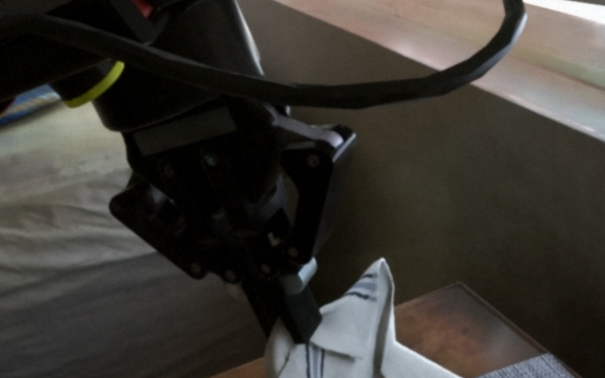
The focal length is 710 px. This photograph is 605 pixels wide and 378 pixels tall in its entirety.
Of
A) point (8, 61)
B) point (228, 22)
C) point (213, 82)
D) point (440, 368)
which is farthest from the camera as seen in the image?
point (440, 368)

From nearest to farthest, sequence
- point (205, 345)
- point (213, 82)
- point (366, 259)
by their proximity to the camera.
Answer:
point (213, 82) → point (205, 345) → point (366, 259)

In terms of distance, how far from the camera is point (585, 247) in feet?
1.749

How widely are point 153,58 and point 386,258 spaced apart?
70.9 centimetres

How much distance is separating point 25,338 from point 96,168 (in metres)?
0.188

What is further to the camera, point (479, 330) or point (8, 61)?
point (479, 330)

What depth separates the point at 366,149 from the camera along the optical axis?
817 mm

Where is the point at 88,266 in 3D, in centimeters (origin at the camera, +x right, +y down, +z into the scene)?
(-20.3, 7.4, 67.0)

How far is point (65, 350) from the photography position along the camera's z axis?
2.269 ft

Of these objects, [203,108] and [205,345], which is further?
[205,345]

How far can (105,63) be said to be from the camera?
218mm

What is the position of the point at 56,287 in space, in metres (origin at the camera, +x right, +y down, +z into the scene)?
(-0.230, 0.092, 0.659)

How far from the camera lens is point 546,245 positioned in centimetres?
57.3

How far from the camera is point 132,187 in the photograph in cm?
33.5

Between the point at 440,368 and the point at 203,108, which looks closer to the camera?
the point at 203,108

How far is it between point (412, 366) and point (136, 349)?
384 millimetres

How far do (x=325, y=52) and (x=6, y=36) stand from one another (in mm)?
668

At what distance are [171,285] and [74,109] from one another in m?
0.314

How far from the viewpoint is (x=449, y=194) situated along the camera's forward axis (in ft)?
2.240

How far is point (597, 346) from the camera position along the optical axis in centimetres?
55.1

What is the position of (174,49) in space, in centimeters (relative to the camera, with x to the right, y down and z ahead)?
(-4.9, -5.3, 26.9)

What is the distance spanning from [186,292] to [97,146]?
204 millimetres

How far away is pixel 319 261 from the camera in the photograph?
1.053 m
